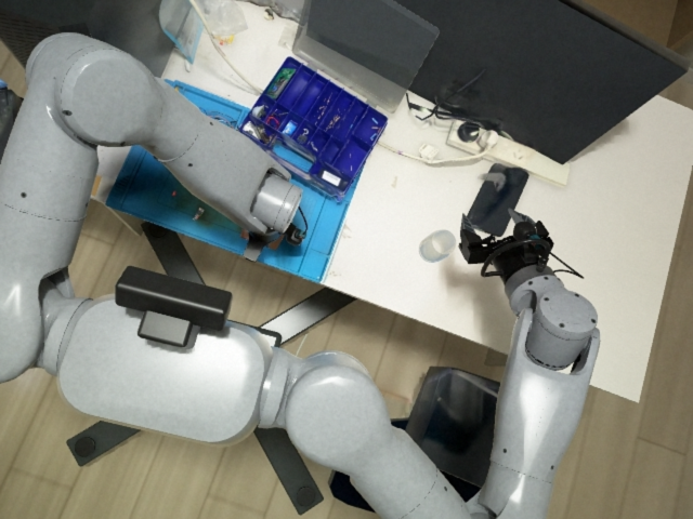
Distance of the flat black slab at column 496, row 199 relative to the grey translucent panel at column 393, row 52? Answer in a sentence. The Euclidean distance from the grey translucent panel at column 393, row 52 to the flat black slab at column 496, row 199 measures 15 inches.
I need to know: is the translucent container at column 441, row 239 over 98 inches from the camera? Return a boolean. false
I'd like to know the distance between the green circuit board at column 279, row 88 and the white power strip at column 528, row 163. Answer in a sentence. The vector from the green circuit board at column 279, row 88 to the white power strip at column 528, row 163 has a length of 22 inches.
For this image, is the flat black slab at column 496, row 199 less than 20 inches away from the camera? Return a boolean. false
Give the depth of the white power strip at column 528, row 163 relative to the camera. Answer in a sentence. The depth of the white power strip at column 528, row 163 is 48 inches.
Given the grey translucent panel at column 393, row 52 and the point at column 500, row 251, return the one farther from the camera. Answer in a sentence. Seen from the camera, of the grey translucent panel at column 393, row 52 and the point at column 500, row 251 the further one is the grey translucent panel at column 393, row 52.
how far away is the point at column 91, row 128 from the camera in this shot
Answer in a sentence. The depth of the point at column 91, row 128 is 22 inches.
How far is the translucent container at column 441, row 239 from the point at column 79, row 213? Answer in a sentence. The Euclidean distance from the translucent container at column 441, row 239 to the point at column 79, row 213 measures 29 inches.
